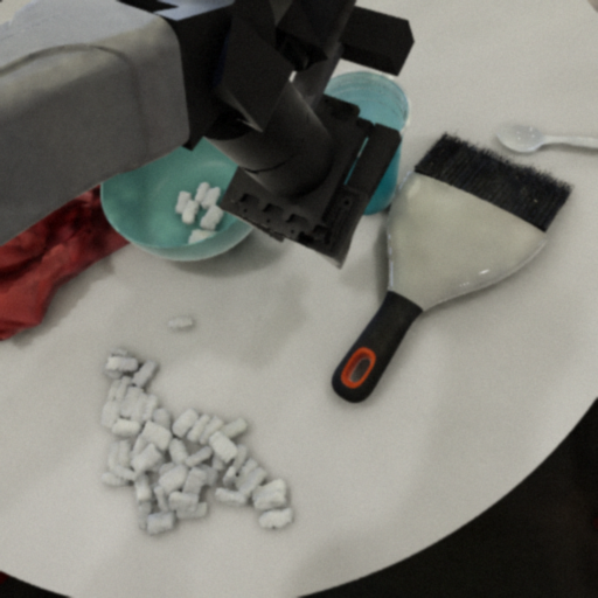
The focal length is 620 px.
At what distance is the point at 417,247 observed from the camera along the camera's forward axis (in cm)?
56.3

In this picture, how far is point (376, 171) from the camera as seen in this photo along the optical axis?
16.99 inches

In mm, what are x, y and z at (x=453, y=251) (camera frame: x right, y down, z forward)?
(138, -42, 555)

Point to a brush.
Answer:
[438, 220]

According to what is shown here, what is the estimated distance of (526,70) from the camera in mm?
672

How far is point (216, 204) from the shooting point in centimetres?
66.1

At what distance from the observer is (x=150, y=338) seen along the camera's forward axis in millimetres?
610

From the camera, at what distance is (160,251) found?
57.8 cm

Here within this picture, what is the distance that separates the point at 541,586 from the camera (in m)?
1.11

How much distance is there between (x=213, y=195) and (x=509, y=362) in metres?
0.34

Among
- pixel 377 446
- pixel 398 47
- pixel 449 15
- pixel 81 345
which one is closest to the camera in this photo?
pixel 398 47

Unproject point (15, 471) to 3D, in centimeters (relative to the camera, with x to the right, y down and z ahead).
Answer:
(-26.1, 15.9, 57.4)

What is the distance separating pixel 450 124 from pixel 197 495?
448 mm

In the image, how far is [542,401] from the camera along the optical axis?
52.1 centimetres

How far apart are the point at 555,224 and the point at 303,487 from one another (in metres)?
0.34

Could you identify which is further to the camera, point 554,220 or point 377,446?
point 554,220

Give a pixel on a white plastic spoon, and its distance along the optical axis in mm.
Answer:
(512, 137), 633 mm

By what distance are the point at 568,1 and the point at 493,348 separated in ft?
1.42

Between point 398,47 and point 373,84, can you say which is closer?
point 398,47
